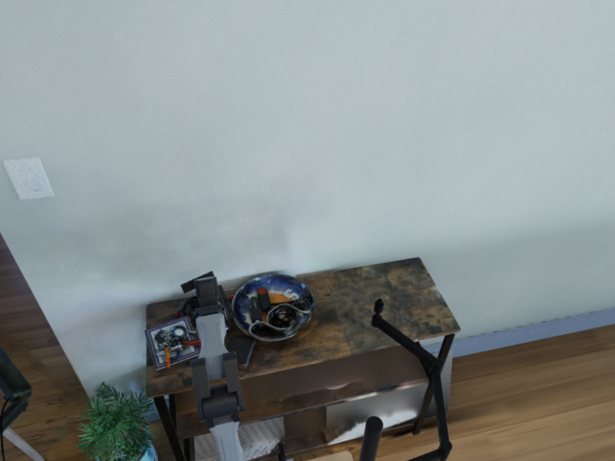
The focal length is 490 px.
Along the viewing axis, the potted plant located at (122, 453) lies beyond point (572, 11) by 0.4 m.
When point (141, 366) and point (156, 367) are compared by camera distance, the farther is point (141, 366).
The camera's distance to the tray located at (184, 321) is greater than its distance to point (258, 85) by 0.3 m.
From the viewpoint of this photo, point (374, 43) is 1.3 m away.
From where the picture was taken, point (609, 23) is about 1.4 m away.
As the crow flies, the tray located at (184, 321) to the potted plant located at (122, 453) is 0.5 m.
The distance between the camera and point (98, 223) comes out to 1.5 m.
